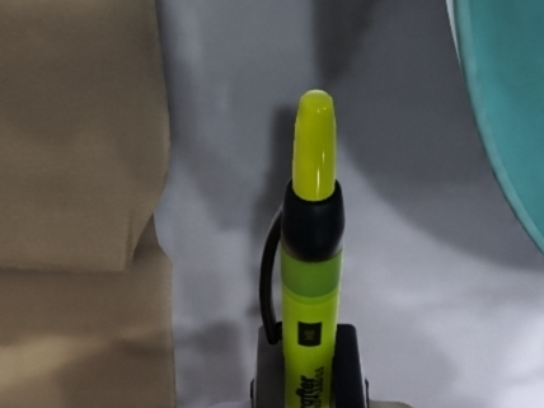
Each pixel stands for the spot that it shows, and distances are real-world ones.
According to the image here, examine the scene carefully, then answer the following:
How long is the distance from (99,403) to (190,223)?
9.4cm

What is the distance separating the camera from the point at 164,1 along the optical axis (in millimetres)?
128

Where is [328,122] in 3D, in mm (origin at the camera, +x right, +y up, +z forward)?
(9, 14, 99)

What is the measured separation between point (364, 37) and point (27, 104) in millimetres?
77

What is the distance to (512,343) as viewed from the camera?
210 mm

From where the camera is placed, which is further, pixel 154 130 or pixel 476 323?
pixel 476 323

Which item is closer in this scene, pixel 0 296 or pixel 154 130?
pixel 154 130

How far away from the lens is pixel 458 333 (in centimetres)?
20.6

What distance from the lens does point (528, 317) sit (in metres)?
0.200

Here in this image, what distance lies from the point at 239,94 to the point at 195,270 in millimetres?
64

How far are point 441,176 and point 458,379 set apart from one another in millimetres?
98

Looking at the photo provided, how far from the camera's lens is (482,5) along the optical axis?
96mm

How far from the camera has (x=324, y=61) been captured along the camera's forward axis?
137 mm

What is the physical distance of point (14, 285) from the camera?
17.4 cm

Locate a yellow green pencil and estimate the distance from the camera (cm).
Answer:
[305, 284], 12.2 cm

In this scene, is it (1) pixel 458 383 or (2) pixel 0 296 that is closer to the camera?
(2) pixel 0 296

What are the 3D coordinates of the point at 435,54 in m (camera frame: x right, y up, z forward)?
(0.038, 0.035, 0.136)

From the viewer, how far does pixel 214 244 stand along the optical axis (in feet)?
0.586
